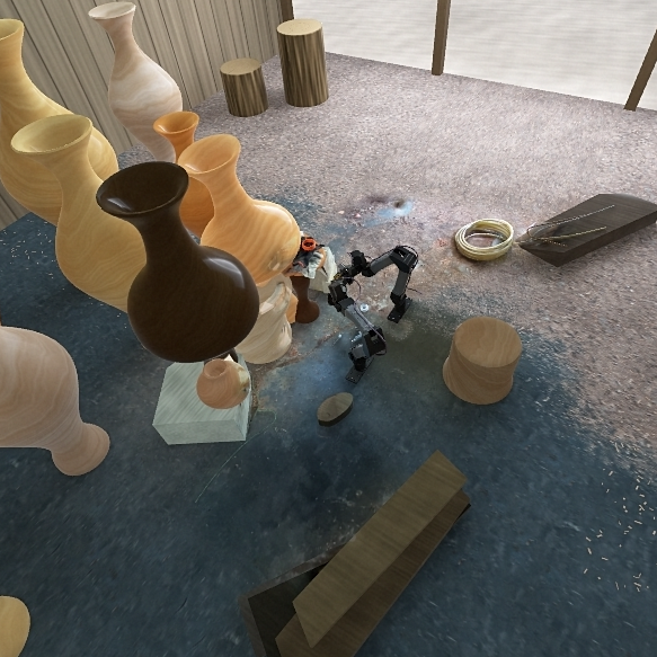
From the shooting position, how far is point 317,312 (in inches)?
104.66

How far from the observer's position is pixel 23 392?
5.406 ft

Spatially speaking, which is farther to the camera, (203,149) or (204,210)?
(204,210)

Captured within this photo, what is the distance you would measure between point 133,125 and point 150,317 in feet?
6.835

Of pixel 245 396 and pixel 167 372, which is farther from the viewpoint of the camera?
pixel 167 372

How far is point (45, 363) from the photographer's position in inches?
67.99

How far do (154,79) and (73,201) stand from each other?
5.332 ft

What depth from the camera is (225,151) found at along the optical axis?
6.488ft

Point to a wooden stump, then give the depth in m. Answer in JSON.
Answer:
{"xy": [470, 358], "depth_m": 2.072}

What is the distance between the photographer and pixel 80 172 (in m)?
1.851

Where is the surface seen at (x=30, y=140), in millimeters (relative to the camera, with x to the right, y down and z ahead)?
(-1139, -719, 1809)

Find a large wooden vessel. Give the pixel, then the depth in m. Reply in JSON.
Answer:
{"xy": [262, 239], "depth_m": 2.098}

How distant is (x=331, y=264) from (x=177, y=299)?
1.232 m

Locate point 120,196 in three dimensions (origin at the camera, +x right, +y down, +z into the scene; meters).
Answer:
(-0.693, -0.437, 1.563)

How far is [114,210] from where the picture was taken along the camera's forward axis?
57.50 inches

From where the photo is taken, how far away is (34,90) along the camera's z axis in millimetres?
2244

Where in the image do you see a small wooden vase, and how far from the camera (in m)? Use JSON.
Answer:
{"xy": [231, 378], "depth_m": 2.032}

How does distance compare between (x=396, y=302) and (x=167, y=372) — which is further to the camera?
(x=396, y=302)

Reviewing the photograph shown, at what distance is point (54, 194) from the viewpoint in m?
2.361

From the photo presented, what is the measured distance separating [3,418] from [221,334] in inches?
31.04

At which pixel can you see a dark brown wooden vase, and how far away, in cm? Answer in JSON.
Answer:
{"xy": [198, 316], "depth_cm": 171.9}
